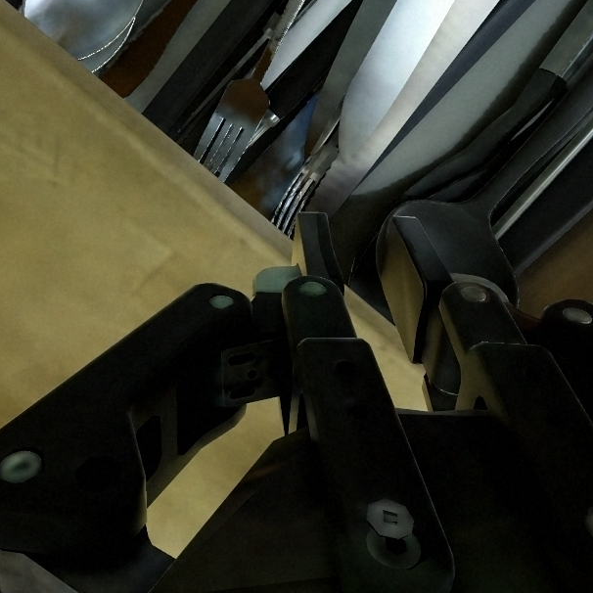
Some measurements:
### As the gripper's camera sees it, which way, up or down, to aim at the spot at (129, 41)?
Up.

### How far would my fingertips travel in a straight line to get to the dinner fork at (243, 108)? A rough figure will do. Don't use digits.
Twenty-one centimetres.

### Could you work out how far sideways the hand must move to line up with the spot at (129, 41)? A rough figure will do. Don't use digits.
Left: ten centimetres.

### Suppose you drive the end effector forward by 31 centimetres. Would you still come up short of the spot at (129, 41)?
No.

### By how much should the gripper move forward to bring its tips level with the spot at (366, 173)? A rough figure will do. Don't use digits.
Twenty-two centimetres.

